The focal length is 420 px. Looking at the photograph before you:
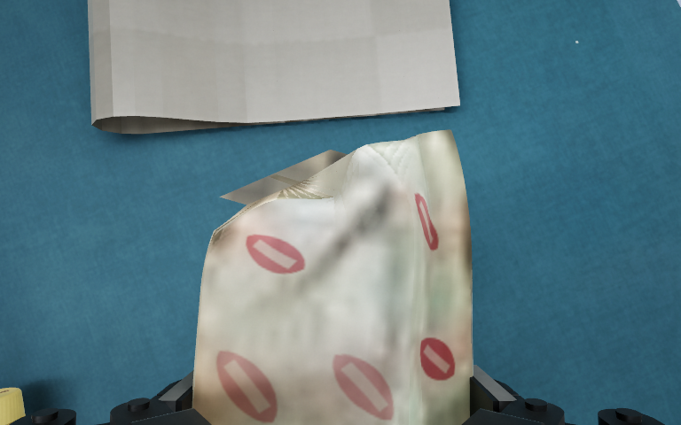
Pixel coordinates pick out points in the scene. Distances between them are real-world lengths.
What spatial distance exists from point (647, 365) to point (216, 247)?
10.52 inches

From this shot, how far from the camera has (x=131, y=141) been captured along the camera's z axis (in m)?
0.26

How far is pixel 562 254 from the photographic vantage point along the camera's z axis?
0.842ft

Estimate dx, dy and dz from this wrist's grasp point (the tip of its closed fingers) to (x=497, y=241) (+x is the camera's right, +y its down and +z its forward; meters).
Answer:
(0.097, -0.045, 0.109)

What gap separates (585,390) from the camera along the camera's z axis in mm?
250

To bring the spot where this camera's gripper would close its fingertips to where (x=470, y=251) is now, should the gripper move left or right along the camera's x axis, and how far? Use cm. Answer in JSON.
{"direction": "right", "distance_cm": 4.0}

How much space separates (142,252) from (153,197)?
3.4cm

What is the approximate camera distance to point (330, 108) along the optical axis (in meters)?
0.26

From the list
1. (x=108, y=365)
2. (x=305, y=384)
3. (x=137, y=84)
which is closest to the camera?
(x=305, y=384)

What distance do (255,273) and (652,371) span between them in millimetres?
259

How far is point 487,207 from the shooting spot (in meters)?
0.26

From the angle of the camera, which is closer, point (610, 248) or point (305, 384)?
point (305, 384)

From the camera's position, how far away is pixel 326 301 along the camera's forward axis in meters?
0.12

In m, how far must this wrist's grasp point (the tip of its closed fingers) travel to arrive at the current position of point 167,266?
0.15

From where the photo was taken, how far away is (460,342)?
126 millimetres

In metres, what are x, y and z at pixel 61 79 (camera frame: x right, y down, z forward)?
(-0.177, -0.085, 0.266)

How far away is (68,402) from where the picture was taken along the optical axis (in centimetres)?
25.0

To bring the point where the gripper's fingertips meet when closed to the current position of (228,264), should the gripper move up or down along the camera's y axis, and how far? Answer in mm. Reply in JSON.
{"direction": "up", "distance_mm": 48}

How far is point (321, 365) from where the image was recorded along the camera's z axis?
4.38 inches

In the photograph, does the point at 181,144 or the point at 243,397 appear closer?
the point at 243,397

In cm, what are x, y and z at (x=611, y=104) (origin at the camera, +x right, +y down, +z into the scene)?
(17.0, -6.8, 26.4)

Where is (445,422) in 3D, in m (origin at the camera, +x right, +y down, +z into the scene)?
(0.031, 0.061, 0.122)

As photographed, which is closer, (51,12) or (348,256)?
(348,256)

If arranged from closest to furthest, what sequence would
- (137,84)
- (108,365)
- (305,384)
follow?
(305,384)
(137,84)
(108,365)

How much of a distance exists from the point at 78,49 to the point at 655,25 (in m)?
0.37

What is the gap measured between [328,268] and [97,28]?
20.9cm

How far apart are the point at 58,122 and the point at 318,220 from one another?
22.8 cm
